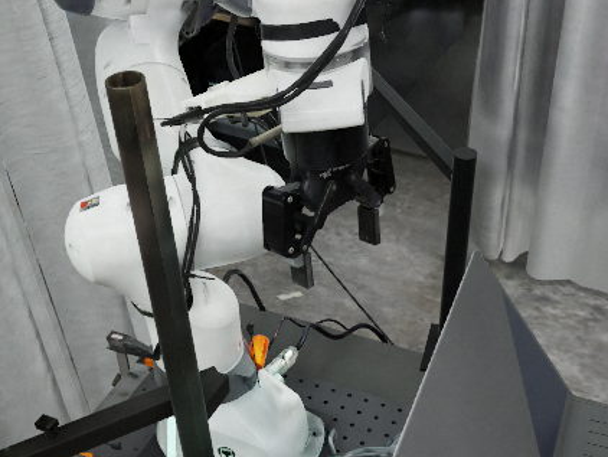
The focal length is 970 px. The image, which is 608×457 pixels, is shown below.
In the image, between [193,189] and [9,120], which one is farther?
[9,120]

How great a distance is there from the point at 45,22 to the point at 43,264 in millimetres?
438

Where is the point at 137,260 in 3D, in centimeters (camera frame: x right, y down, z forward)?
(-17.8, 3.4, 104.1)

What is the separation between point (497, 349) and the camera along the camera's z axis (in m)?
1.074

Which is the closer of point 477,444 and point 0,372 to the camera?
point 477,444

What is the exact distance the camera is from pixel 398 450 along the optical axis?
2.859ft

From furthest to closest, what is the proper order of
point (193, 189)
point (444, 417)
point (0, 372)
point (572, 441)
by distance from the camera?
point (0, 372)
point (572, 441)
point (193, 189)
point (444, 417)

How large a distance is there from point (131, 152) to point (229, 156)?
13.5 cm

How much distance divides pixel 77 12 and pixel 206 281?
35.3 centimetres

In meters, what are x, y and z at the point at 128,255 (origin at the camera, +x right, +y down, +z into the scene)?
(-0.186, 0.029, 1.036)

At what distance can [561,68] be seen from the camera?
103.15 inches

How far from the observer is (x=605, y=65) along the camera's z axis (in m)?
2.591

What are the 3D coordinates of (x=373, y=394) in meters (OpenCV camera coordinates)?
(0.101, 0.239, 1.392)

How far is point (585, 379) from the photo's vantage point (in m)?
2.682

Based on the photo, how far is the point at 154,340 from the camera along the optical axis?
115.8cm

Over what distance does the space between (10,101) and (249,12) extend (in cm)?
86.6

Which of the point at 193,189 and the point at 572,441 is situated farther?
the point at 572,441

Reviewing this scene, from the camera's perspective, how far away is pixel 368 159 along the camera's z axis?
2.924ft

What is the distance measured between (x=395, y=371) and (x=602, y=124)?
151.0cm

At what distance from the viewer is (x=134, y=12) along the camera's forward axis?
1.177 metres

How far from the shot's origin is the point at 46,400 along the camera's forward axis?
177.4cm

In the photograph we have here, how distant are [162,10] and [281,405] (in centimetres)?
50.5

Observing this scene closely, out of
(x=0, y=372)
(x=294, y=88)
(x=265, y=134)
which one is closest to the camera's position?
(x=294, y=88)
